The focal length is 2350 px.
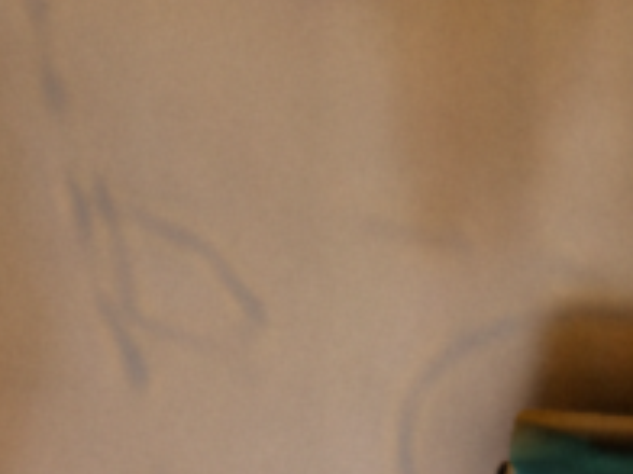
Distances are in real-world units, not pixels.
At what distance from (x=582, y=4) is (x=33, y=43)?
51 millimetres

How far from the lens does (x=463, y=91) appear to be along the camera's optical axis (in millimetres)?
213

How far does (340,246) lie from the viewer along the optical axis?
0.226m

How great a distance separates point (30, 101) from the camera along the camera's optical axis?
223mm

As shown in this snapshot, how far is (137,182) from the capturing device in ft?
0.743

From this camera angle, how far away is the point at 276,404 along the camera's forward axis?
0.787ft

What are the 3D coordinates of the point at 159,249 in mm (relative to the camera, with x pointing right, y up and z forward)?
(-15, -1, 231)

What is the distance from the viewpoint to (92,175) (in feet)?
0.745

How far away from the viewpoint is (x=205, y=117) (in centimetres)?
22.0

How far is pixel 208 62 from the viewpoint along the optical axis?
21.7cm

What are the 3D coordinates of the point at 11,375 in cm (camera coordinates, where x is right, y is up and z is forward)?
(-3.1, -1.4, 24.5)

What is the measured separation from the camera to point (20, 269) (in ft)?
0.774

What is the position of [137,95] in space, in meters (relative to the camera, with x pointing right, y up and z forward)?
(-0.016, 0.013, 0.221)
